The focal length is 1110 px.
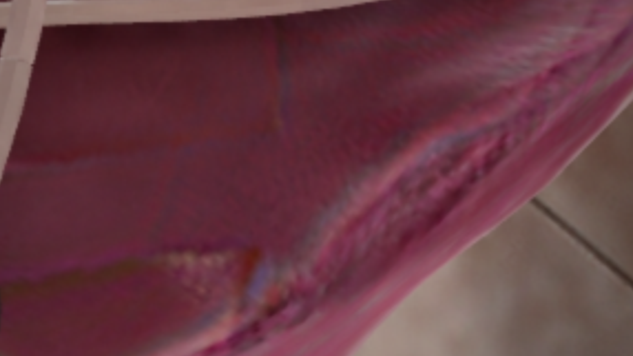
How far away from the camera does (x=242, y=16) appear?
0.265m

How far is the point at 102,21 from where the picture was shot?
265mm

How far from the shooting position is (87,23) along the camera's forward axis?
26.7 centimetres

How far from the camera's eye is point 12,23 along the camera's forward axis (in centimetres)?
20.3

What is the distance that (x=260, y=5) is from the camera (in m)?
0.263

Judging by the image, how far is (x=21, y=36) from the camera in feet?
0.662
